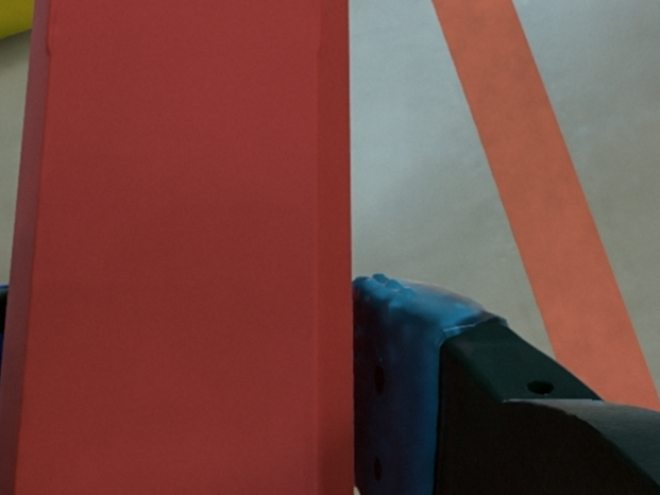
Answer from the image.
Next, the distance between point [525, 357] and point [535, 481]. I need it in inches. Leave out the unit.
0.6

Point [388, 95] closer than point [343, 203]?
no

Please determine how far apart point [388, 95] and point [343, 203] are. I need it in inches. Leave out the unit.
6.3

